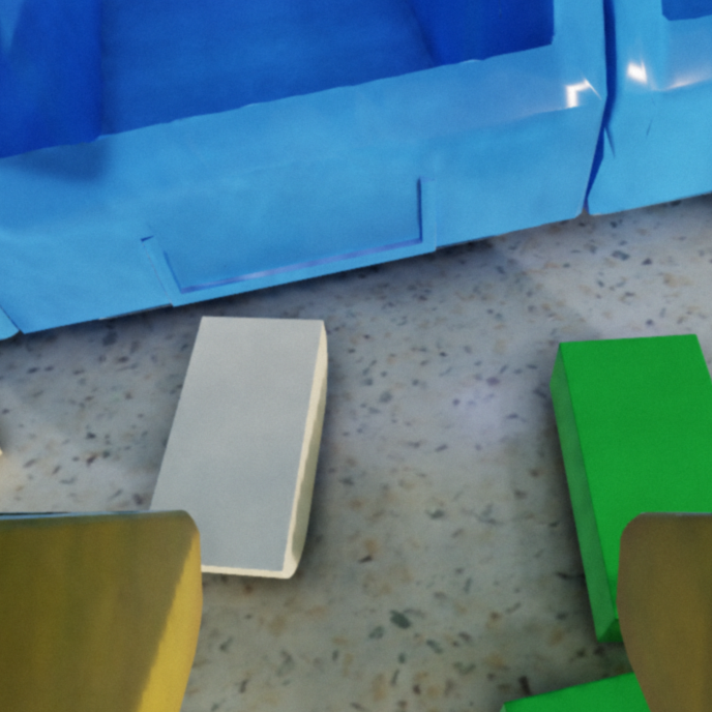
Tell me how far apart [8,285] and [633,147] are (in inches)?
6.12

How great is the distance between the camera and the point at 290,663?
0.16 m

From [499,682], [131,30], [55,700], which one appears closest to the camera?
[55,700]

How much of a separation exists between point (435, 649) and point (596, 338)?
0.309ft

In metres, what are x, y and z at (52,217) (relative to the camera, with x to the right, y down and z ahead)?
(-0.068, -0.031, 0.164)

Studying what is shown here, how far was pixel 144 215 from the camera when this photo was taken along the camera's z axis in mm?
168

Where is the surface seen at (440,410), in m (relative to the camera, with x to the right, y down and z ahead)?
(0.022, 0.014, 0.195)

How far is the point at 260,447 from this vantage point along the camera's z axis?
16.6cm

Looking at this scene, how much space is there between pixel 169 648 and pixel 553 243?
18.1cm

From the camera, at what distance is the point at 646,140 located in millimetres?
179

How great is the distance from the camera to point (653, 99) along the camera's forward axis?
0.17 metres

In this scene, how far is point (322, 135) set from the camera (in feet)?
0.53

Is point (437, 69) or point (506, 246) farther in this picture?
point (506, 246)

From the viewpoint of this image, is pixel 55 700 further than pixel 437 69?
No

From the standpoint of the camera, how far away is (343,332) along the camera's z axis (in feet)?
0.69

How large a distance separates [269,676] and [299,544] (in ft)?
0.10

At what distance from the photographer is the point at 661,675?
73 mm
